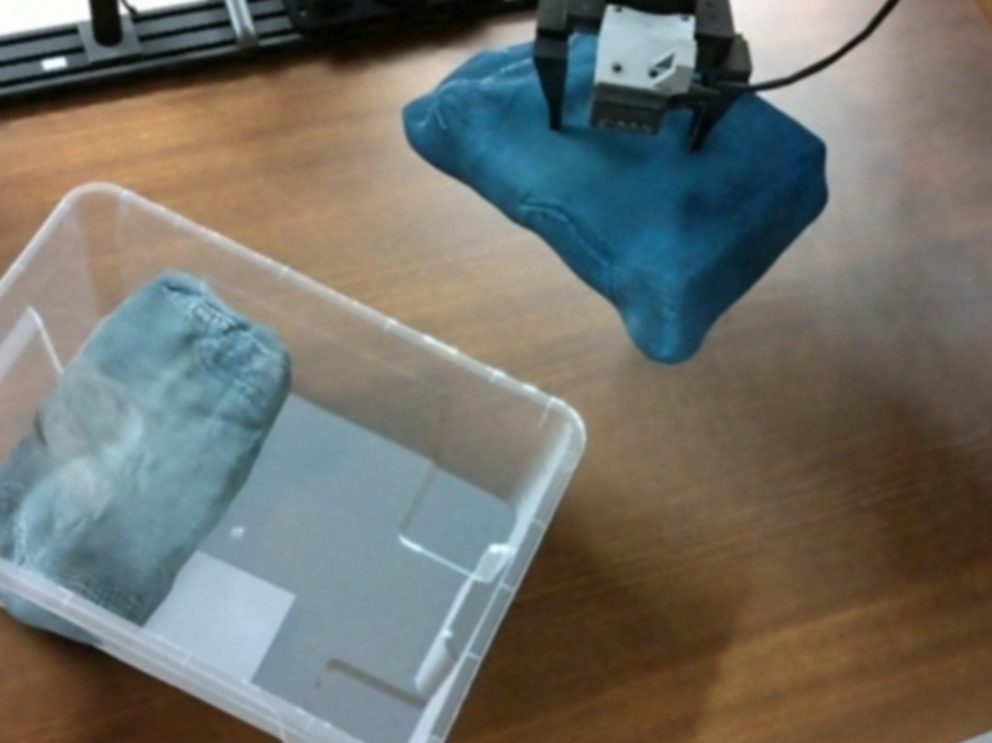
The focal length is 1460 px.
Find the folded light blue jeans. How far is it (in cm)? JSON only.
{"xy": [48, 509], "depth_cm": 94.9}
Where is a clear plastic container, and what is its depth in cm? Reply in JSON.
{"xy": [421, 545], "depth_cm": 105.3}
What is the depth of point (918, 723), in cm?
105.4
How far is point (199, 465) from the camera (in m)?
1.010
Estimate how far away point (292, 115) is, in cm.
120.5
